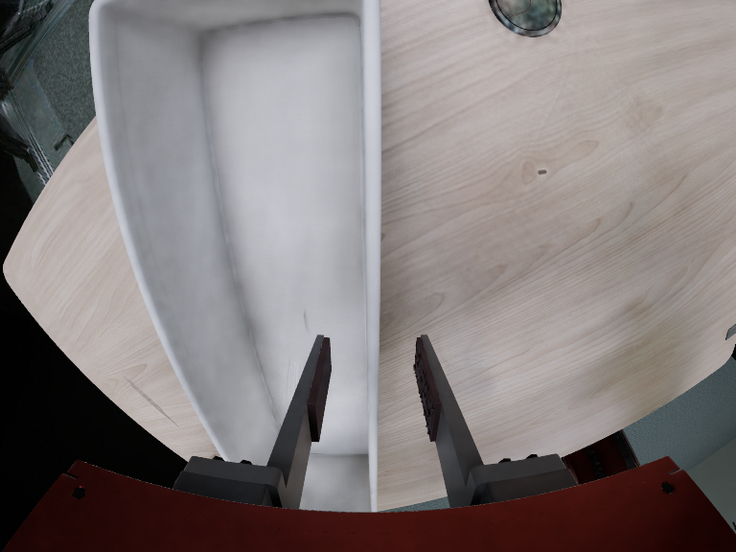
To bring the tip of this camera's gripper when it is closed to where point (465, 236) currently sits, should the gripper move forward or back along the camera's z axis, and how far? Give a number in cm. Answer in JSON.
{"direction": "forward", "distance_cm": 5.6}

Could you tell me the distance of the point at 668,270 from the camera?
0.237m

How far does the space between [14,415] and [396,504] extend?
1244 millimetres

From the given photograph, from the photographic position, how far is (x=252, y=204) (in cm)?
20.0

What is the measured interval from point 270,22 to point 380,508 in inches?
23.37

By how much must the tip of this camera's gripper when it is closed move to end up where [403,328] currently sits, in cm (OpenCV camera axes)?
(2.6, 0.2, 9.6)

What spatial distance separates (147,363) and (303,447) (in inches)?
11.12

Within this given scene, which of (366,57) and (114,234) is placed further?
(114,234)

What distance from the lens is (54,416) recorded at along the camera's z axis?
0.805 meters

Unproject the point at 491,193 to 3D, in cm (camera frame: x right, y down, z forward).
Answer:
(7.9, -5.3, 20.9)

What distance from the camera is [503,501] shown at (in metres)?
0.061

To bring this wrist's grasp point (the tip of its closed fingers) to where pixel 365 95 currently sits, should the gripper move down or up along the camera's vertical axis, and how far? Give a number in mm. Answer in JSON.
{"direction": "up", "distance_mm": 92}

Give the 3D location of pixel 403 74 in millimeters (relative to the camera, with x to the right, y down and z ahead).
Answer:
(20, -114, 173)

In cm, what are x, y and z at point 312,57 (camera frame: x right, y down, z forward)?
(-2.9, -11.6, 15.8)

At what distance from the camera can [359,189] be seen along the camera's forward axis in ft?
0.653

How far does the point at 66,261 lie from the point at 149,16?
250 millimetres

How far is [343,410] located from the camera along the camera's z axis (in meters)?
0.298

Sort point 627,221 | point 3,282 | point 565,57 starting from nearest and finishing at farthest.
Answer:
point 565,57 → point 627,221 → point 3,282

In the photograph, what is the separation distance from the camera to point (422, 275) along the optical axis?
0.792 feet

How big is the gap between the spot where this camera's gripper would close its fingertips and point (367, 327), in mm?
36

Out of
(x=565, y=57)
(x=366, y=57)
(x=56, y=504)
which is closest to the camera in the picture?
(x=56, y=504)

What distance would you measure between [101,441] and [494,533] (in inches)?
57.25

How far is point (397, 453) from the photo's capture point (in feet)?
1.198

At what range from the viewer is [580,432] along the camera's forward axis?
362 millimetres

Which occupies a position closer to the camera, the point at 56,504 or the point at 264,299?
the point at 56,504

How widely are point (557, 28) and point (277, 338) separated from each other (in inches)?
11.33

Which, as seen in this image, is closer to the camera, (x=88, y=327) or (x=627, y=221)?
(x=627, y=221)
